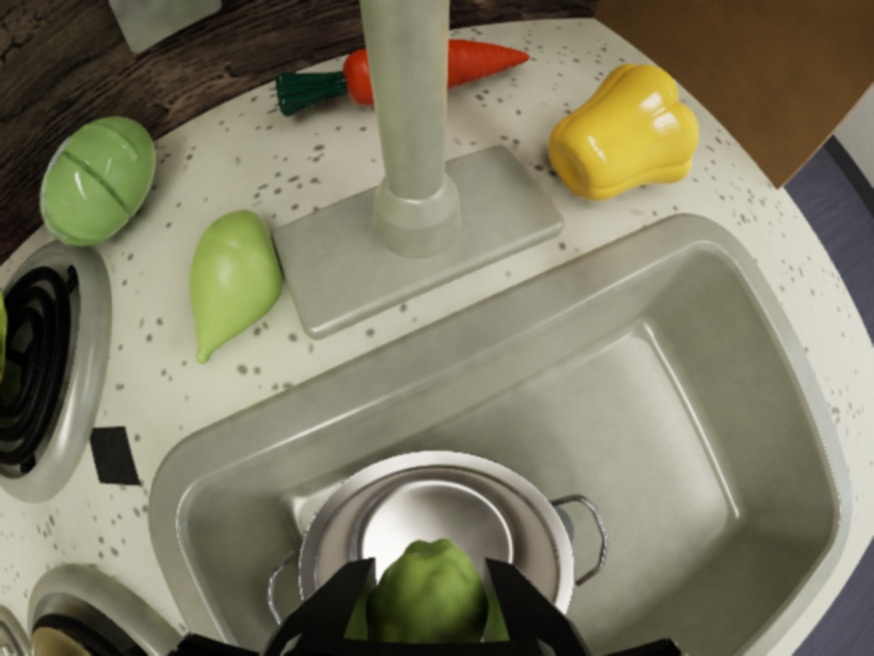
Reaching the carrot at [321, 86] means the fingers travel 5 cm left, 18 cm up and 3 cm forward.
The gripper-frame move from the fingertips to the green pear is 7 cm left, 9 cm up and 1 cm forward.
